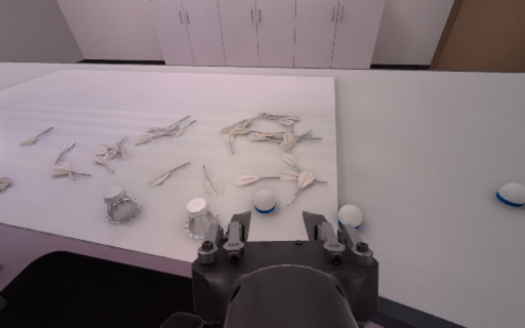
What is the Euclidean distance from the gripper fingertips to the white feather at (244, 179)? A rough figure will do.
5 inches
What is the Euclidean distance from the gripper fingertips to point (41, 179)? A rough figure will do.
15 inches
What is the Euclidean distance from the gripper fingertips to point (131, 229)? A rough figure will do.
7 inches
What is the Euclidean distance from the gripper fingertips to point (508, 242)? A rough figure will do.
10 inches
